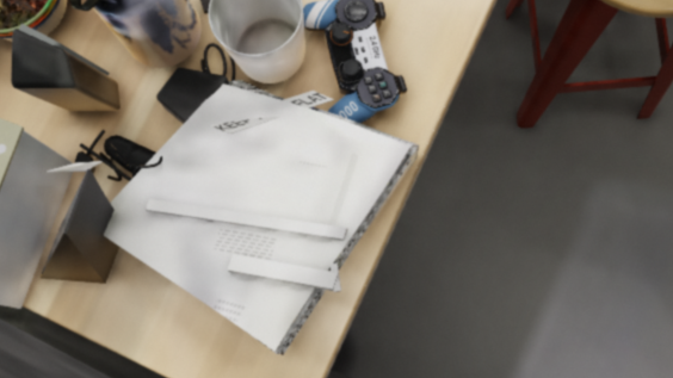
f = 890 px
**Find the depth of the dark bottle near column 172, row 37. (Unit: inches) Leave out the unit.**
37.8

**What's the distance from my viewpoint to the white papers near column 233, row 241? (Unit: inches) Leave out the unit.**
35.5

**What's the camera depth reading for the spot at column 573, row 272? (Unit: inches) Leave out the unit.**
77.7

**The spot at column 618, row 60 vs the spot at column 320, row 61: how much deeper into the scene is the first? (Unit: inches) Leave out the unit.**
40.8

